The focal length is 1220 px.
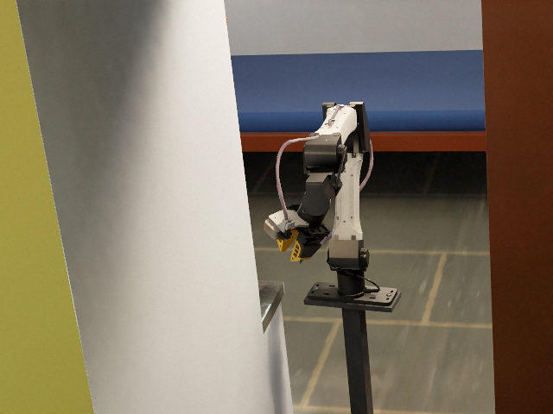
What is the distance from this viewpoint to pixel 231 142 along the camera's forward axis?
2065mm

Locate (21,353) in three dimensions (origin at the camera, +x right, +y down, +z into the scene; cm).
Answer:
(-31.9, 18.3, 152.2)

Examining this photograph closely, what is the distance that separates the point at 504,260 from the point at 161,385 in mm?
976

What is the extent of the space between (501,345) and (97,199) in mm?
1285

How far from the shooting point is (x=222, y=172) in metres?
2.021

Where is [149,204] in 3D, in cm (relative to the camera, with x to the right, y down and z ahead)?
(-17.7, -0.3, 170.7)

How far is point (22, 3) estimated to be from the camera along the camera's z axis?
133.4cm

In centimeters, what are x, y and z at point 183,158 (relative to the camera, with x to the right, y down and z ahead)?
(-14.0, -7.4, 183.8)

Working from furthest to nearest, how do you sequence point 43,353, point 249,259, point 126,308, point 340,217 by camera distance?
point 340,217 > point 249,259 > point 126,308 > point 43,353

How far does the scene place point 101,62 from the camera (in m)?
1.541

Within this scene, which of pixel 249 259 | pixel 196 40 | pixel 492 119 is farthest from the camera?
pixel 492 119

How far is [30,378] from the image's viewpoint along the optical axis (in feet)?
5.035

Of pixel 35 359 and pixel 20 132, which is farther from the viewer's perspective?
pixel 35 359

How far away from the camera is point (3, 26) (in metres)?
1.338

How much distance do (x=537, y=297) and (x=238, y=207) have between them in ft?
2.428

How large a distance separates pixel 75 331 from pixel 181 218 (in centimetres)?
38.3

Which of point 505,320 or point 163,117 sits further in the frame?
point 505,320

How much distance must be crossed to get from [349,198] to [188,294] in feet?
2.981

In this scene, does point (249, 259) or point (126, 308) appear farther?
point (249, 259)

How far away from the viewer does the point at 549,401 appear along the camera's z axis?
259.5cm

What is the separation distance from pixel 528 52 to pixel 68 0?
1.116 meters

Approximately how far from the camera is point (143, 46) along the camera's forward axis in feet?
5.508

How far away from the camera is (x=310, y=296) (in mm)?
2803
